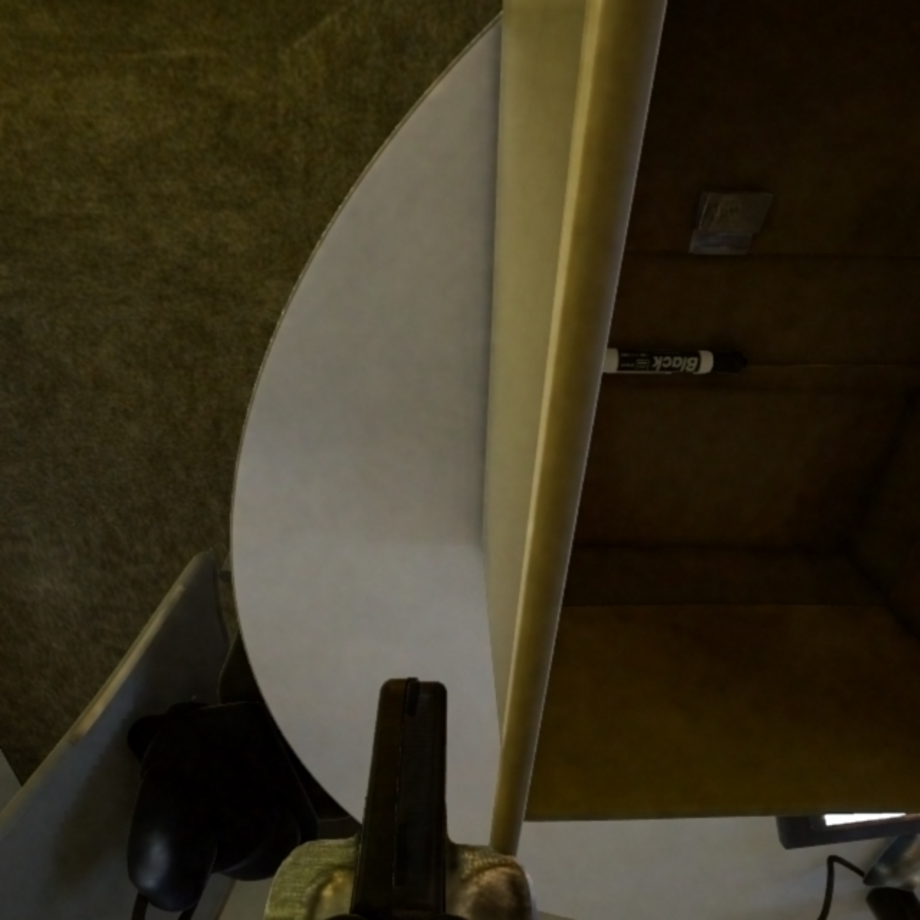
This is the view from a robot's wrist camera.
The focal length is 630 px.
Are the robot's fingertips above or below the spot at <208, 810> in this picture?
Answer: above
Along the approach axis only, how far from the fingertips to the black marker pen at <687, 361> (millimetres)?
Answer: around 377 millimetres
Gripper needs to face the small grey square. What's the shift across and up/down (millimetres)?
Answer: right by 191 millimetres / up by 14 millimetres
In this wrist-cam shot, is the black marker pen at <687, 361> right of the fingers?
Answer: yes
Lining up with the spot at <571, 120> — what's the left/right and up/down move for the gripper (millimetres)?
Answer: right by 43 millimetres / up by 91 millimetres
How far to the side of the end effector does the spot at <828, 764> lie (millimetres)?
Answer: right by 245 millimetres
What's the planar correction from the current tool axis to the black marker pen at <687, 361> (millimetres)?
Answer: right by 182 millimetres / down by 82 millimetres
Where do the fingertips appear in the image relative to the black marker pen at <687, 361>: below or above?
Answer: below
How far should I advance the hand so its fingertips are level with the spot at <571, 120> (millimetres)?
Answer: around 149 millimetres
